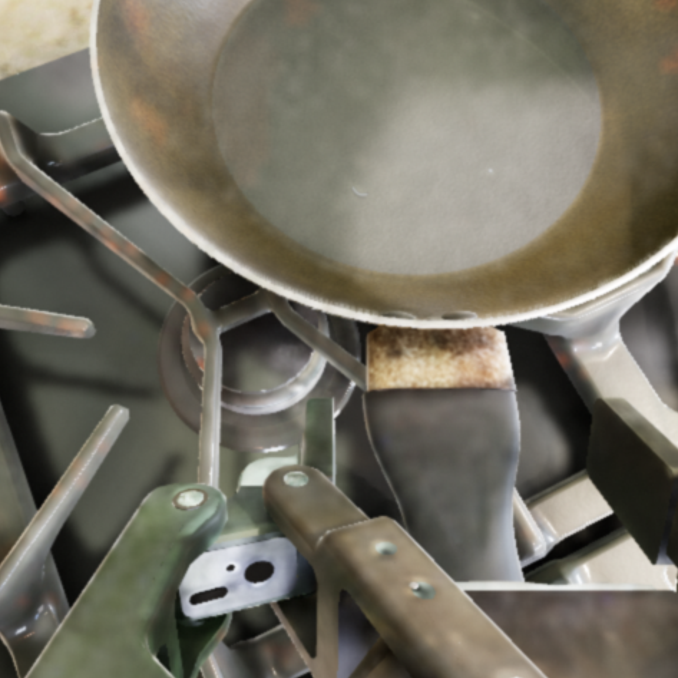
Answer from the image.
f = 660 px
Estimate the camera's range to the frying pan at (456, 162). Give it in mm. 231 mm
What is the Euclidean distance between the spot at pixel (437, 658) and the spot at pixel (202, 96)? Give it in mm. 208 mm
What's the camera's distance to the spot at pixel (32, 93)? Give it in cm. 30.1 cm
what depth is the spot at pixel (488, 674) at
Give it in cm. 7.3 cm
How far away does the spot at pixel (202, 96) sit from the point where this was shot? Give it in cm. 23.3 cm
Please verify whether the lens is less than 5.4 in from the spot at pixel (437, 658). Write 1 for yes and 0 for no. 1
